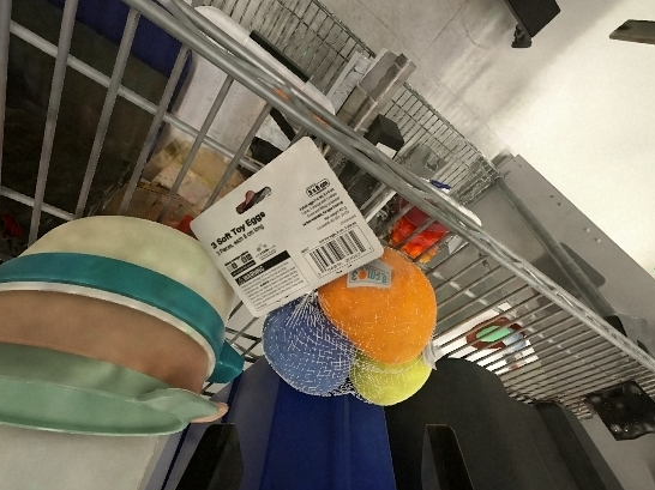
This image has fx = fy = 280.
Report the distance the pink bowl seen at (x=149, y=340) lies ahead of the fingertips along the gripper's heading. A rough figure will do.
5 centimeters
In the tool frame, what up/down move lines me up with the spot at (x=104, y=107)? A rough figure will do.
10 centimeters up
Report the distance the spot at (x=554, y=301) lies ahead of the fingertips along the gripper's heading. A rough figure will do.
15 centimeters
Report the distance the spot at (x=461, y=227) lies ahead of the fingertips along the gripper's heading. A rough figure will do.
12 centimeters
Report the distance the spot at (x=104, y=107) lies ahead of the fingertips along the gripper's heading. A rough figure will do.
8 centimeters
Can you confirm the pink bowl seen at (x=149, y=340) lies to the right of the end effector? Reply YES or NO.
NO
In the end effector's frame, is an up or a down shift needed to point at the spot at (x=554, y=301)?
down
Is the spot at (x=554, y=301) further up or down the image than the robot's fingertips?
up
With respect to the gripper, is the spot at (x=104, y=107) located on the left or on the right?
left
